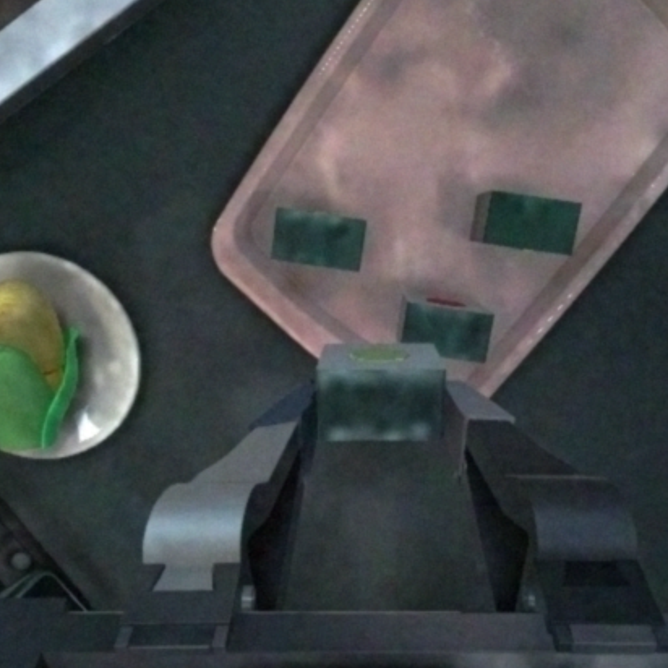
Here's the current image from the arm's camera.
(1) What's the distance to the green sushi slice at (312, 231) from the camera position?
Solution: The depth is 245 mm.
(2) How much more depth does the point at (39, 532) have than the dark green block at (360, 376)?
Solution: By about 148 mm.
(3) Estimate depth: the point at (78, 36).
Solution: Looks like 243 mm.
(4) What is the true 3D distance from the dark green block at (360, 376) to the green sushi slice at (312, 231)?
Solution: I'd say 94 mm.
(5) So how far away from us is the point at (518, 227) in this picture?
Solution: Close to 240 mm.
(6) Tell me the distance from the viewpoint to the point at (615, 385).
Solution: It's 289 mm away.
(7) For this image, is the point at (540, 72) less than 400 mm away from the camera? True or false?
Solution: True
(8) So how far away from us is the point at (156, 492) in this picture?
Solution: It's roughly 311 mm from the lens.
